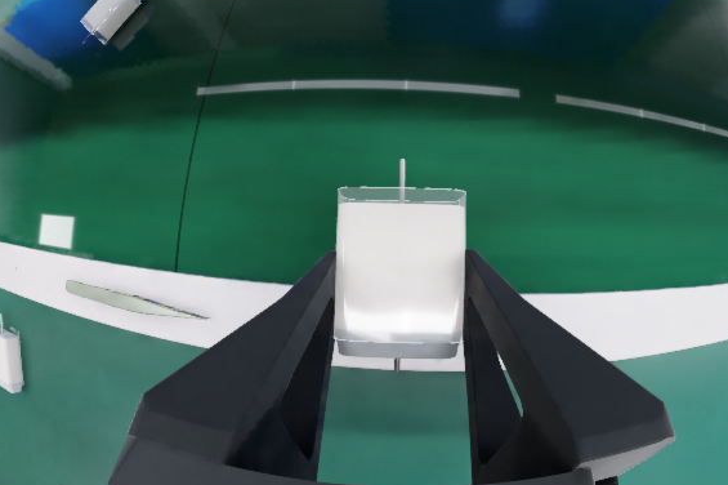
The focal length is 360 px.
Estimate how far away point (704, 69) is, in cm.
19.7
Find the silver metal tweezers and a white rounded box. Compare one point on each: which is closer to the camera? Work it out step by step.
Silver metal tweezers: at (95, 294), depth: about 17.2 cm
White rounded box: at (416, 276), depth: about 10.5 cm
Comparison: 10.5 < 17.2
Closer to the camera: white rounded box
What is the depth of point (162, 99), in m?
0.203
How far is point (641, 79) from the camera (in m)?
0.196
